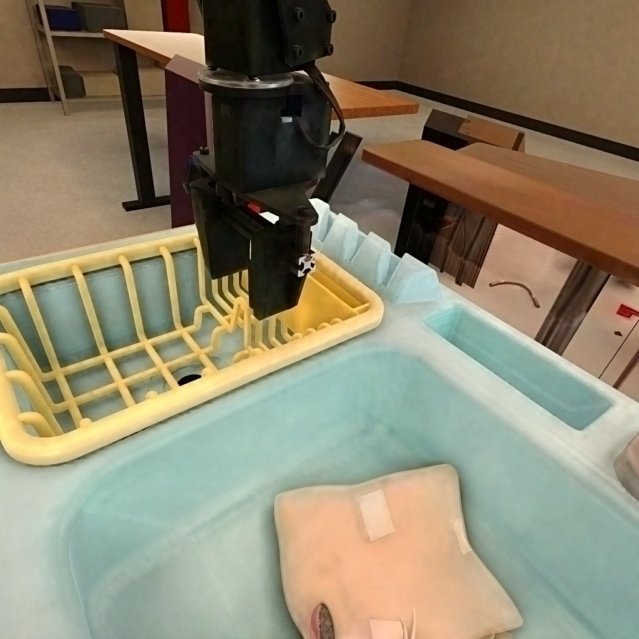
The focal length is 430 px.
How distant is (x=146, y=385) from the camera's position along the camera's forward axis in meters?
0.26

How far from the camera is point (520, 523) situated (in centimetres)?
19.4

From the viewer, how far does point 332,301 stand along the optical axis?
0.807 ft

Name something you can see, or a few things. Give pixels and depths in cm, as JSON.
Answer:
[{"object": "beige cloth pouch", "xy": [420, 553], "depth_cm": 17.5}, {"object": "dish rack", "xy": [320, 315], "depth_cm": 25.6}]

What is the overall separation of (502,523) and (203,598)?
135 mm

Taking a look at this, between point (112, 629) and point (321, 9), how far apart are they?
256mm

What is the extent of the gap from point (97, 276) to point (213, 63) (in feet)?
0.46

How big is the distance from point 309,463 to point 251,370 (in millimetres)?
67

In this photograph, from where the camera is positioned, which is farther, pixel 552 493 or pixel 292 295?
pixel 292 295

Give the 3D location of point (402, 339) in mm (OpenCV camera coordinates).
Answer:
(44, 11, 230)

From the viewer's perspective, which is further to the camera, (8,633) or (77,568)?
(77,568)

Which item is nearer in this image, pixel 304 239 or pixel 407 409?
pixel 304 239

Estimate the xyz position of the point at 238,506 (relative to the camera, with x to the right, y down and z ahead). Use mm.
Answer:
(-38, 88, 204)

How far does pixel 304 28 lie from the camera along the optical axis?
0.570 ft

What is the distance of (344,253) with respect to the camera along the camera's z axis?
0.28 m

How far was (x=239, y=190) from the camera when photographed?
0.662 feet

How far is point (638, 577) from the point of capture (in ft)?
0.53

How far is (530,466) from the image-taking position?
187 millimetres
